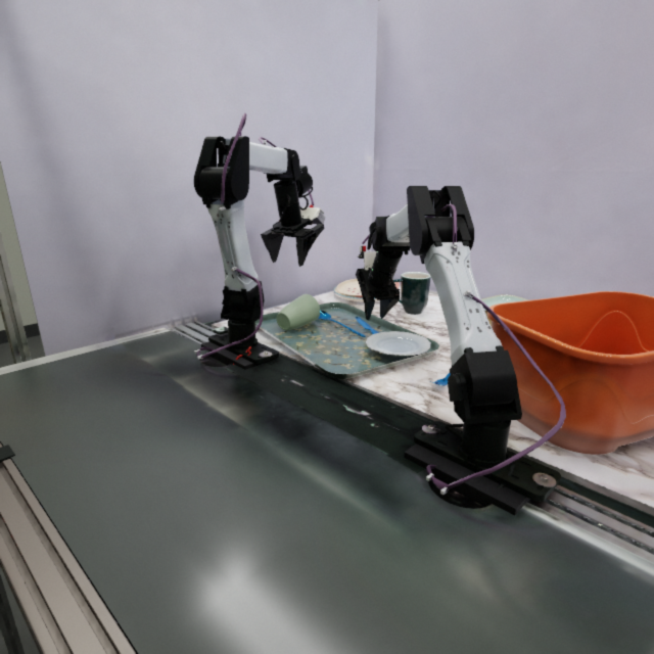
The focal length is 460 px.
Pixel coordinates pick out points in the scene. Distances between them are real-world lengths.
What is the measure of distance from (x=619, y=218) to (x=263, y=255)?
0.975m

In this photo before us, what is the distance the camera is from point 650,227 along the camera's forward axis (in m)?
1.130

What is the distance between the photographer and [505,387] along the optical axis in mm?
633

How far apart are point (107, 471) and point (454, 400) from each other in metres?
0.506

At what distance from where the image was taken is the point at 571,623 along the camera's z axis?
1.473 feet

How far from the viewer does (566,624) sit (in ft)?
1.469

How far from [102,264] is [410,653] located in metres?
1.024

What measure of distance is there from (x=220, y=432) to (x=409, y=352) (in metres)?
0.476

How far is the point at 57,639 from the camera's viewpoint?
445 millimetres

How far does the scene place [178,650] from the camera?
424mm

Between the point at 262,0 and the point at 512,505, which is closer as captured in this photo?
the point at 512,505

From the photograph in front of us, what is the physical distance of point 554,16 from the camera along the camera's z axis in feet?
3.854

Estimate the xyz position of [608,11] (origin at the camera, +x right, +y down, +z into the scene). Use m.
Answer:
(0.662, -0.742, 1.092)

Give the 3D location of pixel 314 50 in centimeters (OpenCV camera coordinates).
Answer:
(-3.8, -83.2, 139.7)

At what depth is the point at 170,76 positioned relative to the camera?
1.129 meters

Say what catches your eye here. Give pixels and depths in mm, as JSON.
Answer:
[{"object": "light green cup", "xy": [311, 308], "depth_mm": 1228}, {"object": "light blue scalloped plate", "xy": [403, 341], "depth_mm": 1112}]

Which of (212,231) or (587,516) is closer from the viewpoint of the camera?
(587,516)

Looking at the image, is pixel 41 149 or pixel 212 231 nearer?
pixel 41 149
